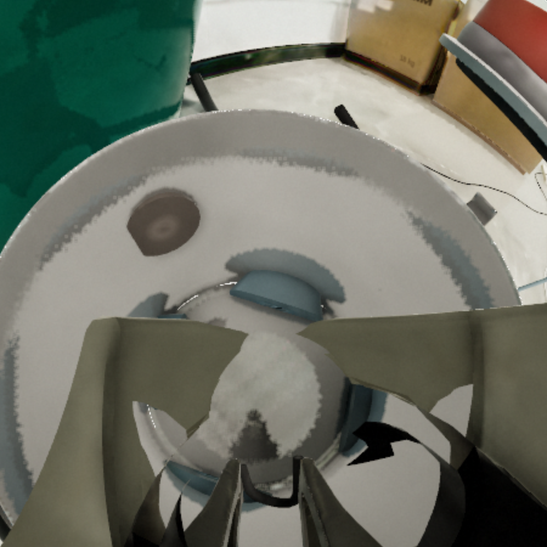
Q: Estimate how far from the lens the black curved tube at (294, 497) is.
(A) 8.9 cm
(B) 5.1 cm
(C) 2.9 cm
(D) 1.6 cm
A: A
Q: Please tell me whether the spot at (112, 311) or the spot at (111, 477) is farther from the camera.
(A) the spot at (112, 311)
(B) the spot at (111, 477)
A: A
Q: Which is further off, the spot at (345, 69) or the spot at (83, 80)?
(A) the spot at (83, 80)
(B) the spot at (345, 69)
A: B
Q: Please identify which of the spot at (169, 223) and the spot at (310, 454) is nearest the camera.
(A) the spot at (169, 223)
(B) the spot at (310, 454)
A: A
